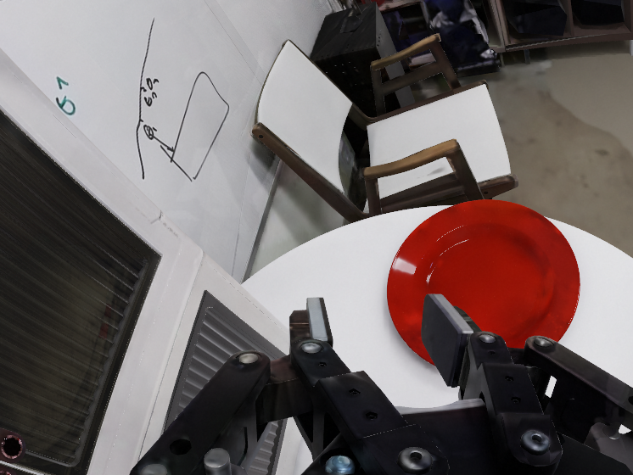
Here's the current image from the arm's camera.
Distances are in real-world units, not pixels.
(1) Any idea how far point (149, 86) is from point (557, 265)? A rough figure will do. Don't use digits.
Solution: thirty inches
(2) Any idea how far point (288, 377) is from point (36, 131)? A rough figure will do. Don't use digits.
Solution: ten inches
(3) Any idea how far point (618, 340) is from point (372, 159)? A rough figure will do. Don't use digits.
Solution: forty-one inches
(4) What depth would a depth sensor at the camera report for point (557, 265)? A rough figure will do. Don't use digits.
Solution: nineteen inches
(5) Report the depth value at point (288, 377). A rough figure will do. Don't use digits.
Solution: four inches
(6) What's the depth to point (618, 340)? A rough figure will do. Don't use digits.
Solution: sixteen inches
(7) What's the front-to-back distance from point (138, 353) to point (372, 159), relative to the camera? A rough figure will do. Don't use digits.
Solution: forty-two inches
